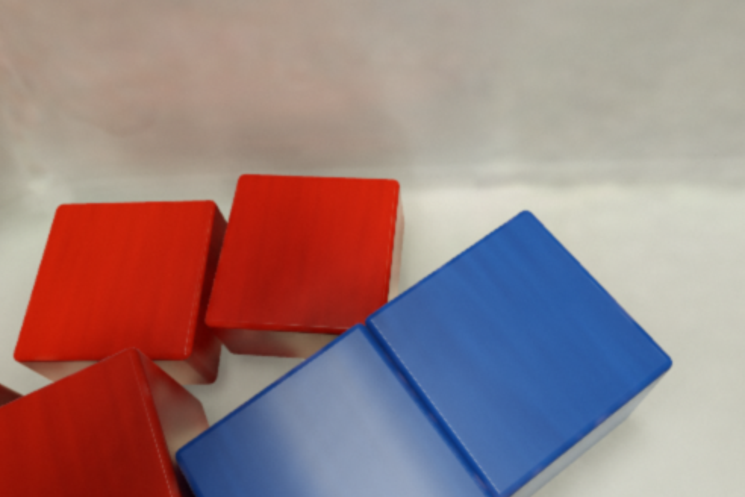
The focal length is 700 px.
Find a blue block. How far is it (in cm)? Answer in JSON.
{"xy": [483, 350], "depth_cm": 9.8}
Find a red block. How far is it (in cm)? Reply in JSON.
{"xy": [309, 232], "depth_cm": 12.7}
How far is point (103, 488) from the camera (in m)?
0.092
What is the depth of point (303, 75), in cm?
12.8
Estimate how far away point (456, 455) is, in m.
0.091
